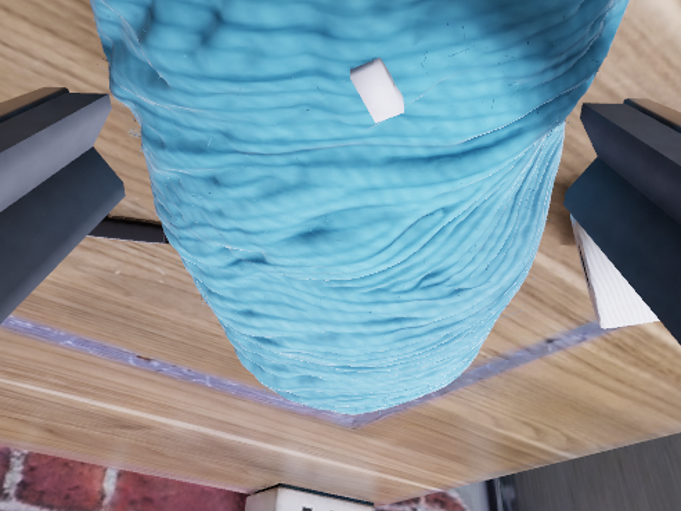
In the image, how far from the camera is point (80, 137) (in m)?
0.094

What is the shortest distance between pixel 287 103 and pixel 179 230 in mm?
56

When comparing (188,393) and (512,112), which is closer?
(512,112)

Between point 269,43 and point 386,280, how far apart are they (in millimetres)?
61

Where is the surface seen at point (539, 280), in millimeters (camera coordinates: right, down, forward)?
(104, 13, 302)

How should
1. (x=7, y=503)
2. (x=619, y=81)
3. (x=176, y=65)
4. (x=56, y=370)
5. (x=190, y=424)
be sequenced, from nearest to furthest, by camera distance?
(x=176, y=65) → (x=619, y=81) → (x=56, y=370) → (x=190, y=424) → (x=7, y=503)

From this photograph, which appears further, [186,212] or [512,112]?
[186,212]

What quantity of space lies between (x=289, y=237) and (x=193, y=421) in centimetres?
41.8

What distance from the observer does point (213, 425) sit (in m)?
0.498

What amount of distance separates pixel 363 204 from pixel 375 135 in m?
0.015

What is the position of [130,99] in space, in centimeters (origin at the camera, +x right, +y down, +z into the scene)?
(-3.8, -2.9, 10.5)

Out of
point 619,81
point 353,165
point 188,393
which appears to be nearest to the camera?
point 353,165

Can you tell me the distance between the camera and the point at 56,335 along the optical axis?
1.203 ft

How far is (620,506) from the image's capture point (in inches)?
63.08

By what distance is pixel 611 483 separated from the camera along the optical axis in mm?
1643

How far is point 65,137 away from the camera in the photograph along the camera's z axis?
0.281ft

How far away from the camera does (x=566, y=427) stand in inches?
19.00

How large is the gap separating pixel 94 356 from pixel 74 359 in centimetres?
1.6

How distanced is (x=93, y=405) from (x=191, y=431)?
0.088 m

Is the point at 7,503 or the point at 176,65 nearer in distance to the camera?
the point at 176,65

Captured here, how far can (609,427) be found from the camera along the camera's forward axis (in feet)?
1.576

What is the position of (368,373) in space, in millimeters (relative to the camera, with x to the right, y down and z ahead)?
(8, 32, 161)

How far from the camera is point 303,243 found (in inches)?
4.45
